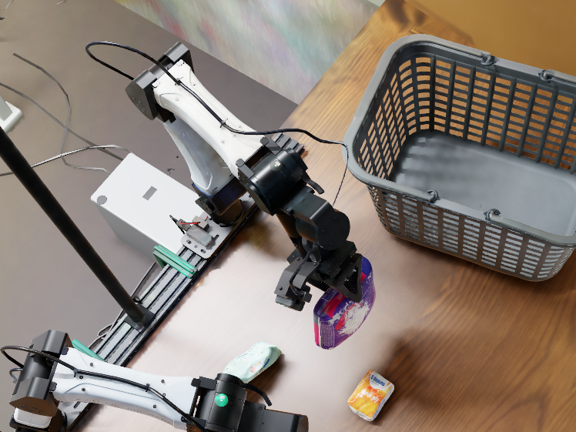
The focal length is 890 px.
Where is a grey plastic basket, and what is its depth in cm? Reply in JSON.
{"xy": [473, 216], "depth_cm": 137.8}
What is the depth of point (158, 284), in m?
1.646
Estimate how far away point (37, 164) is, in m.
2.660
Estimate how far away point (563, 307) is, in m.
1.596
